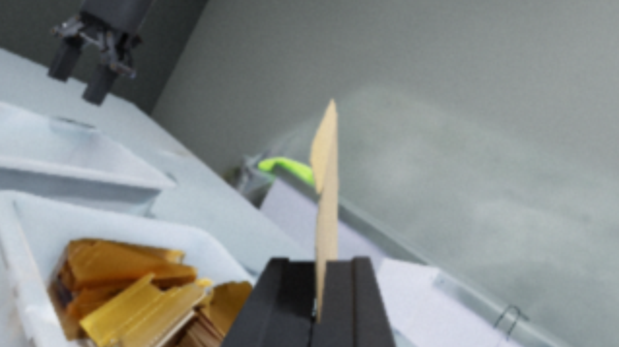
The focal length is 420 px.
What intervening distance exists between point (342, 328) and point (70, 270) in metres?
0.390

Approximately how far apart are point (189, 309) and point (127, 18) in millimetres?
421

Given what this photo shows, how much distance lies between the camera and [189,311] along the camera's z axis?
0.388 metres

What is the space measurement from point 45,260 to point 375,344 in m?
0.469

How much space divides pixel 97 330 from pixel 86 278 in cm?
4.8

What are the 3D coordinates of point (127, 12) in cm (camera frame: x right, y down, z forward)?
(-24.3, -21.8, 60.4)

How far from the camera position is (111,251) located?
0.442 m

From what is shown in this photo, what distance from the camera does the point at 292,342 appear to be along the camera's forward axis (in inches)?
2.99

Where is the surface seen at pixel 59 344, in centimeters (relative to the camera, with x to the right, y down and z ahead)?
(-14.6, 10.2, 26.7)

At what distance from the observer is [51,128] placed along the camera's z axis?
0.745 m

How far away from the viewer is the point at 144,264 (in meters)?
0.452

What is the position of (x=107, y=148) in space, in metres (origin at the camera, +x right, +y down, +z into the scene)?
(-0.349, -0.043, 0.787)

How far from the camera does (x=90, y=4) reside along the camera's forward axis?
24.64 inches

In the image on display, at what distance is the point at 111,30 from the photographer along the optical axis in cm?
61.4

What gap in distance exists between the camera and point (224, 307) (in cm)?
42.0

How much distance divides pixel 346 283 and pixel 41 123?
2.545 feet

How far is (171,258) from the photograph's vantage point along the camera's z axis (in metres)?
0.519

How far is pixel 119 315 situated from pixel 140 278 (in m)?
0.046
